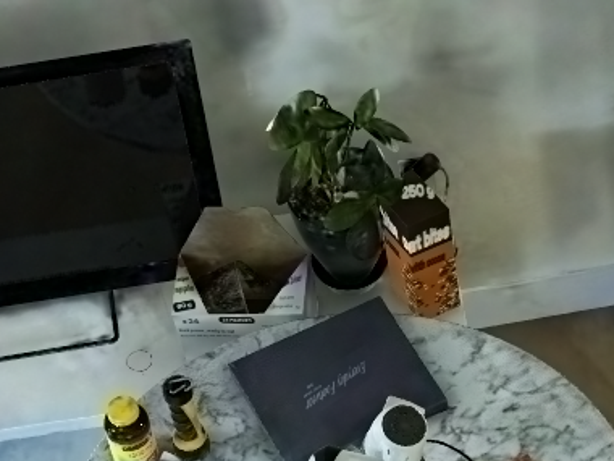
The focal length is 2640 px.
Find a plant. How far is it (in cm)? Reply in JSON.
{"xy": [330, 177], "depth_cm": 494.1}
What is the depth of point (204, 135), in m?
4.795
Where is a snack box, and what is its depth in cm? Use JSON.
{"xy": [406, 230], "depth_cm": 477.6}
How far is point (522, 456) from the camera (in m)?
4.653
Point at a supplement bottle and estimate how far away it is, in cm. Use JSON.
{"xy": [133, 448], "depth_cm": 464.4}
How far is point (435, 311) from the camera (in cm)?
502.4
